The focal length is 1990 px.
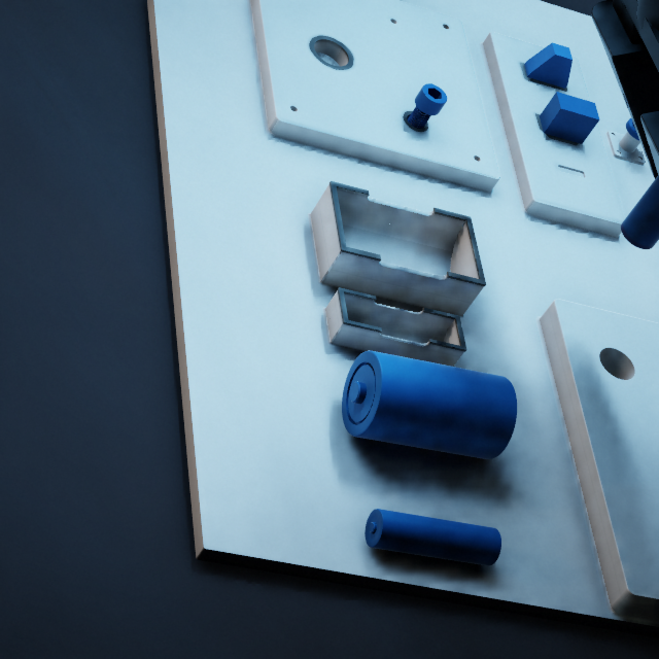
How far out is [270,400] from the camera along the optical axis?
0.74m

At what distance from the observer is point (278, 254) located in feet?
2.62

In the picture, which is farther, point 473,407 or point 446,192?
point 446,192

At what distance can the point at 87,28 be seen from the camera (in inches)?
33.55

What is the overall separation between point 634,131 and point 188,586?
378 mm

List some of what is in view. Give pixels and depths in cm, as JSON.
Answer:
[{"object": "thin blue cylinder", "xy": [395, 539], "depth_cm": 71.0}, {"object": "large blue cylinder", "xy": [480, 425], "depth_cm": 74.7}, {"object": "small blue bolt", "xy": [431, 94], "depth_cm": 87.8}]

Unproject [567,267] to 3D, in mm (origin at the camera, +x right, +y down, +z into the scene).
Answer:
(105, -27, 879)

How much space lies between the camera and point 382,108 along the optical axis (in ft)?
2.89

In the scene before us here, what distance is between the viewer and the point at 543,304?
85.4cm

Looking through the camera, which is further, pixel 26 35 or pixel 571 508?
pixel 26 35

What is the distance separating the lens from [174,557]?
2.243 feet

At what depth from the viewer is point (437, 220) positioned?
0.83 meters

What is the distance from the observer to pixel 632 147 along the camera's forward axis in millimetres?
956

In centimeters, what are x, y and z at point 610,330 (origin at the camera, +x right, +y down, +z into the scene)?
(11.8, 0.0, 84.0)

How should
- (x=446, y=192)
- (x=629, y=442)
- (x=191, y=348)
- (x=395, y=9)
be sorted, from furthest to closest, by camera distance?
(x=395, y=9) > (x=446, y=192) > (x=629, y=442) > (x=191, y=348)

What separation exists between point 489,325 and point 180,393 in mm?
155

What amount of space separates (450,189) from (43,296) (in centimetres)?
21.8

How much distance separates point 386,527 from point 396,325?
115 millimetres
